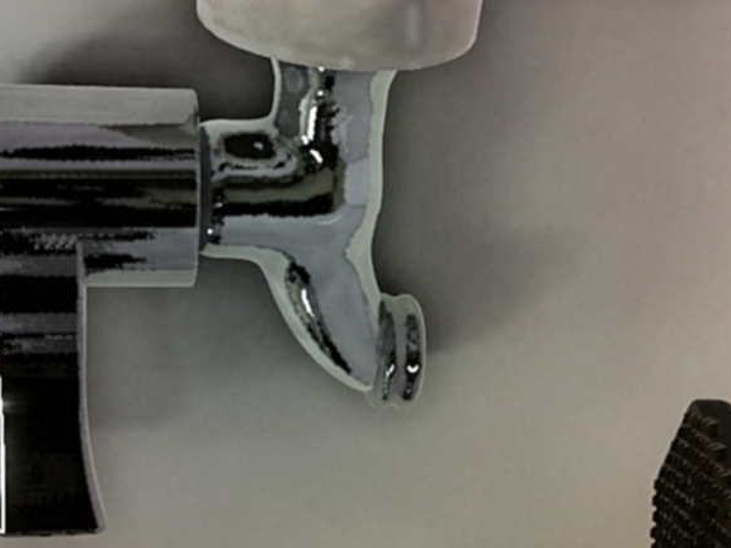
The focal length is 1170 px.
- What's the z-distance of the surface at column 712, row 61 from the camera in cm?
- 19.4 cm.
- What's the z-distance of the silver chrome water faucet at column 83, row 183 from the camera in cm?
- 15.2 cm.
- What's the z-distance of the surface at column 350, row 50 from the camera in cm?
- 14.3 cm.
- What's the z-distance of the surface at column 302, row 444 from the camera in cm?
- 20.4 cm.
